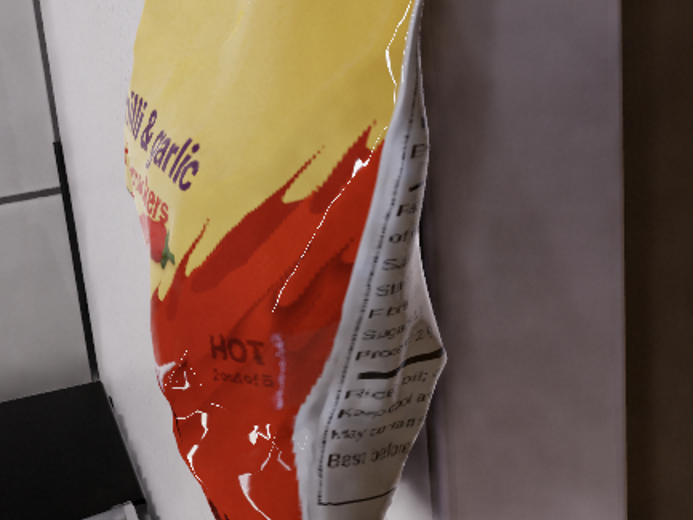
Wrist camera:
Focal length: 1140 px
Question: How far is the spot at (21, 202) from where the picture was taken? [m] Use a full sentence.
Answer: Seen from the camera, the spot at (21, 202) lies at a depth of 0.794 m.

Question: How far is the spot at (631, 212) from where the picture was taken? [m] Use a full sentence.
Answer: Seen from the camera, the spot at (631, 212) lies at a depth of 0.242 m.

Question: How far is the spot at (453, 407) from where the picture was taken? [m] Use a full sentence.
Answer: Seen from the camera, the spot at (453, 407) lies at a depth of 0.204 m.

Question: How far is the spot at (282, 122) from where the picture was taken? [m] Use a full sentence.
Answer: Seen from the camera, the spot at (282, 122) lies at a depth of 0.161 m.

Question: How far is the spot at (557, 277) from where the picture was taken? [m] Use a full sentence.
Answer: Seen from the camera, the spot at (557, 277) lies at a depth of 0.203 m.

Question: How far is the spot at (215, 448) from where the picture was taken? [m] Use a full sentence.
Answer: Seen from the camera, the spot at (215, 448) lies at a depth of 0.176 m.

